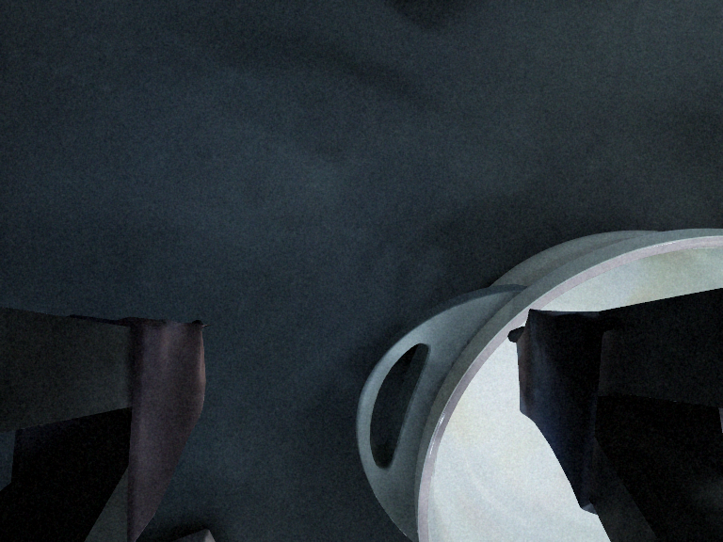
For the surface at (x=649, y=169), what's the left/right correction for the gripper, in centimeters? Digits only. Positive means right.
+8.0
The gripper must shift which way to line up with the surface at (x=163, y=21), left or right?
left
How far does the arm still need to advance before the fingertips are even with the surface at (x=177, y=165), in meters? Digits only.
0.092
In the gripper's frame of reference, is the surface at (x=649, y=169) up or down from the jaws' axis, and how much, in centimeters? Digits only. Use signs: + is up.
+1.8
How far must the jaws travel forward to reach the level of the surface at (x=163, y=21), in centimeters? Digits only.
9.3
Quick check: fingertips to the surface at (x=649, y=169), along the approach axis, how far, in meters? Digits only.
0.092
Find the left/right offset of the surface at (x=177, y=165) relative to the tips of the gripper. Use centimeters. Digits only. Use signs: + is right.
-5.1
